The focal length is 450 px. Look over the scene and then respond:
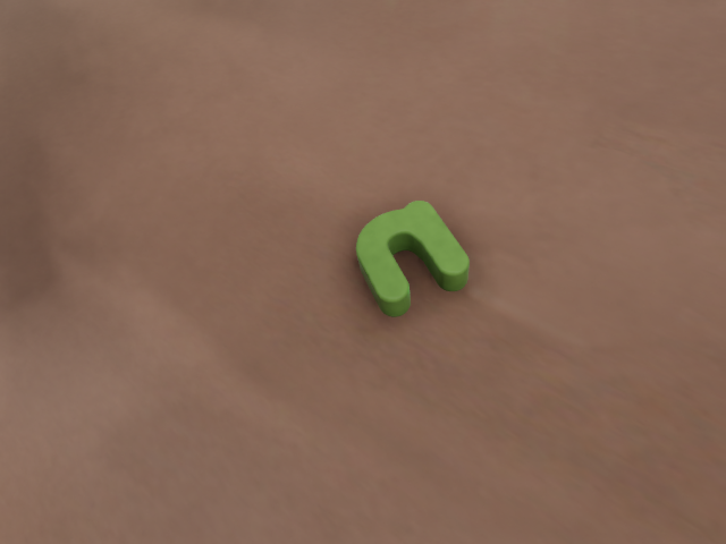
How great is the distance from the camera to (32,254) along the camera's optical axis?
14.1 cm

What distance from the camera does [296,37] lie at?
7.64 inches

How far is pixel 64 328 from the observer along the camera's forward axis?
0.404ft

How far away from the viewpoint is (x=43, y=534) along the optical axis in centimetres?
9.4

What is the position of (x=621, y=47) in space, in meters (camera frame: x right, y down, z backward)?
(0.091, -0.079, -0.159)

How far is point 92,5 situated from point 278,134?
17.5 centimetres

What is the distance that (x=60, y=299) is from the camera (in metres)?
0.129

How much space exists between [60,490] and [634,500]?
117 mm

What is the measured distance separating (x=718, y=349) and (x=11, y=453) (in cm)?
15.9

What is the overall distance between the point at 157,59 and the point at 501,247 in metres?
0.176

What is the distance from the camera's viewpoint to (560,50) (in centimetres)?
16.3

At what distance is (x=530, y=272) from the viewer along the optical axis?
0.369 ft

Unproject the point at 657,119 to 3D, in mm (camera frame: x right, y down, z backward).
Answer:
(89, -46, -136)

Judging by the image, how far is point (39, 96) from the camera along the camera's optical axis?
0.645 ft

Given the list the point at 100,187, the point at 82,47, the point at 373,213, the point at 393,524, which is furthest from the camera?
the point at 82,47

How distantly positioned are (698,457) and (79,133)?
0.215 metres

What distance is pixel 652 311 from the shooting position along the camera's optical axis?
0.336 ft

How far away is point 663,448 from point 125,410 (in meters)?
0.116

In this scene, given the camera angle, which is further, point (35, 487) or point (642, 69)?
point (642, 69)

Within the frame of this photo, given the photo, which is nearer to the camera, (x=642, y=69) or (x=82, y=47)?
(x=642, y=69)

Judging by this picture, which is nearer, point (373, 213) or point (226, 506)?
point (226, 506)

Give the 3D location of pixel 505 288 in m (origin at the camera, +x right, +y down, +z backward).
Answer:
(0.035, 0.004, -0.111)

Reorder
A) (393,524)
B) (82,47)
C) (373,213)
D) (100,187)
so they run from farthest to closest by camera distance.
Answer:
(82,47)
(100,187)
(373,213)
(393,524)
